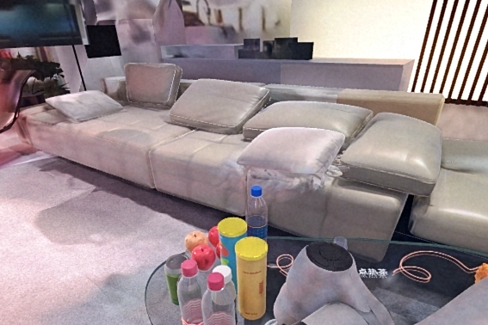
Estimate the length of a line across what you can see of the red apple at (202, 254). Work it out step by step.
Actual size ~ 7.2 cm
Endpoints: (197, 246), (211, 268)
Apparent size = sqrt((211 - 197)**2 + (268 - 246)**2) = 26 px
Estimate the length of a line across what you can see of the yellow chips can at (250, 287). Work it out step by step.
Actual size ~ 6.5 cm
Endpoints: (237, 287), (265, 287)
Apparent size = 265 - 237 = 28 px
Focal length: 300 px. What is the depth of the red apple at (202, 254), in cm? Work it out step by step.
Depth = focal length * actual size / apparent size = 300 * 7.2 / 26 = 83.1 cm
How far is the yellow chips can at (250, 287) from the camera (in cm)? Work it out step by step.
Depth = focal length * actual size / apparent size = 300 * 6.5 / 28 = 69.6 cm
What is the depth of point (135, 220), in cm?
180.8
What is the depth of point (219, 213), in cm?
183.8
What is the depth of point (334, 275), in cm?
42.4
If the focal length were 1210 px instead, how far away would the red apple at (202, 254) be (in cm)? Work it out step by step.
Depth = focal length * actual size / apparent size = 1210 * 7.2 / 26 = 335.1 cm
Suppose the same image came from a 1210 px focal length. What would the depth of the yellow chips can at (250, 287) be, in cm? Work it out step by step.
Depth = focal length * actual size / apparent size = 1210 * 6.5 / 28 = 280.9 cm
